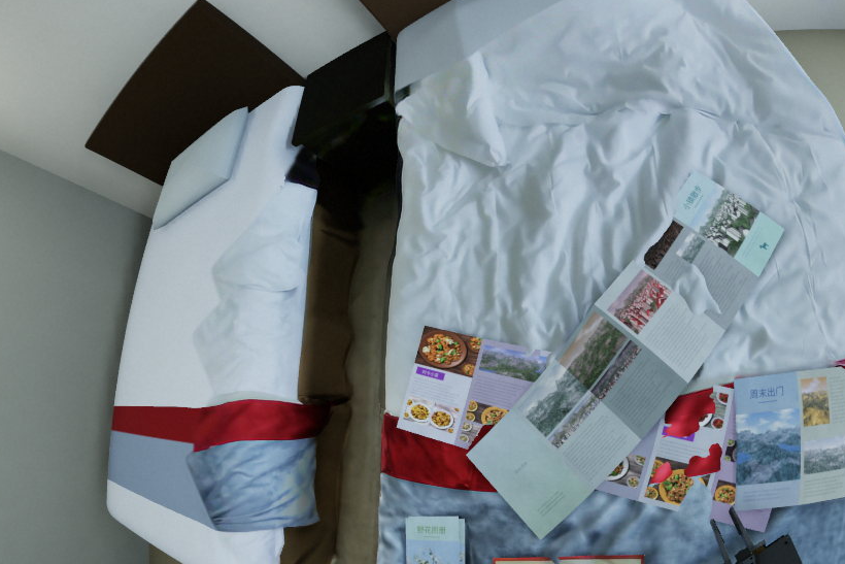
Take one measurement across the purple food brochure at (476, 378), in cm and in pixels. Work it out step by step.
Real size ≈ 21.9 cm
Edge pixels: (458, 446), (487, 340)
Size in the image = √((487 - 458)² + (446 - 340)²) = 110 px
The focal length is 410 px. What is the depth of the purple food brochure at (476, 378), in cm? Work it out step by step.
Distance from the camera = focal length · real size / size in the image = 410 · 21.9 / 110 = 81.6 cm
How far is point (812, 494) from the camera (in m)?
0.367
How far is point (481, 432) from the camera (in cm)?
76.7
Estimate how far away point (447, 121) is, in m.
0.965
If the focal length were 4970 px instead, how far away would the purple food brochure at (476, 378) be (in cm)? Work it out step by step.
Distance from the camera = focal length · real size / size in the image = 4970 · 21.9 / 110 = 989.5 cm
